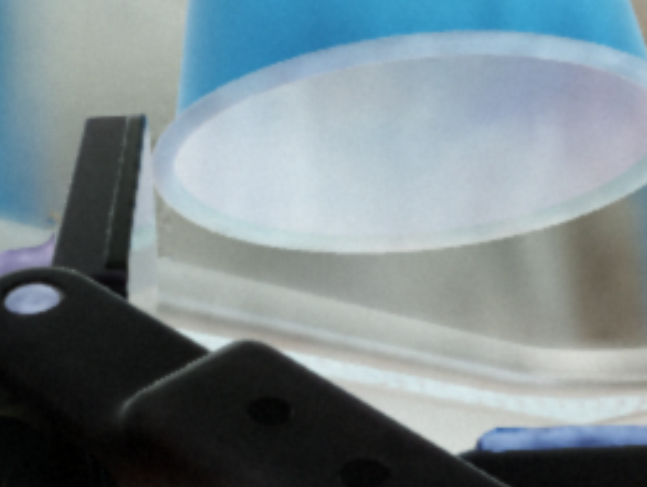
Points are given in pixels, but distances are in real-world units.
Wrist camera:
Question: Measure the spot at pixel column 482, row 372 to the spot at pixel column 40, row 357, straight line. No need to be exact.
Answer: roughly 11 in

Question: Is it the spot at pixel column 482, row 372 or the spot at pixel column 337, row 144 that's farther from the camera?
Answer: the spot at pixel column 482, row 372

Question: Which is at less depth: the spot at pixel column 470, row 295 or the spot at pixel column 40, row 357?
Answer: the spot at pixel column 40, row 357

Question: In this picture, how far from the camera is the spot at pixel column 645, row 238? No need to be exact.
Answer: roughly 17 in

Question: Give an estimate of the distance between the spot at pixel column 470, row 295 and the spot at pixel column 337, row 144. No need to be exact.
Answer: roughly 5 in

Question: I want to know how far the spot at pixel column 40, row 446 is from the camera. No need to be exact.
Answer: roughly 4 in

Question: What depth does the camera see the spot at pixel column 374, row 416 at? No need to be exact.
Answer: roughly 4 in

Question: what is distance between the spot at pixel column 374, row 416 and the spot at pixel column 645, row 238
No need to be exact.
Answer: roughly 13 in

